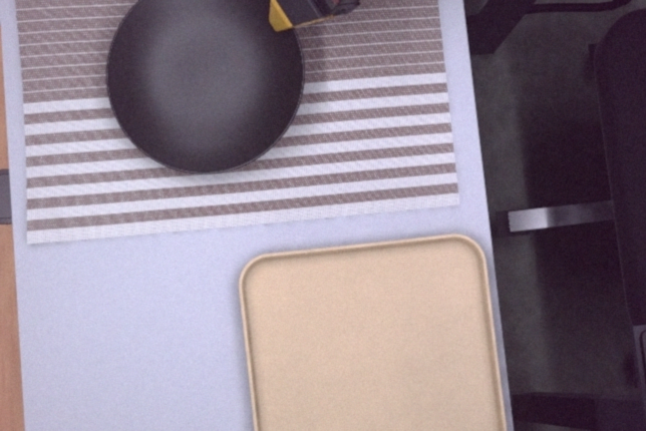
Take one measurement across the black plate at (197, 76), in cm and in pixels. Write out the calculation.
Physical span ≈ 20.7 cm
Edges: (106, 87), (304, 87)
Span in pixels = 304 - 106 = 198 px
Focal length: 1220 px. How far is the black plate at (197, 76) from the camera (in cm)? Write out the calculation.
Distance = focal length · physical span / span in pixels = 1220 · 20.7 / 198 = 127.5 cm
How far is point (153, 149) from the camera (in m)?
1.28
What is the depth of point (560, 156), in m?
2.09
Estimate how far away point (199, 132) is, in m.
1.28
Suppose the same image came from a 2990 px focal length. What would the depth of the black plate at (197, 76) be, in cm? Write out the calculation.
Distance = focal length · physical span / span in pixels = 2990 · 20.7 / 198 = 312.6 cm
